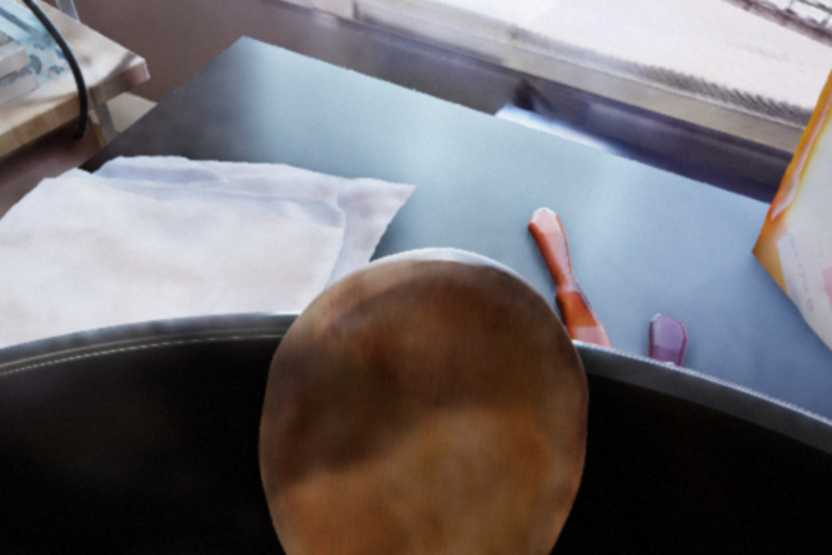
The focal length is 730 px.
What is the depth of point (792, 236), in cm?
47.1
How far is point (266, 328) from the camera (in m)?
0.109
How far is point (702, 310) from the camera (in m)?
0.474
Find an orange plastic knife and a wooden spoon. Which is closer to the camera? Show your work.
Orange plastic knife: pixel (579, 325), depth ≈ 46.2 cm
Wooden spoon: pixel (442, 499), depth ≈ 11.9 cm
Compare the depths: 11.9 < 46.2
Closer: wooden spoon
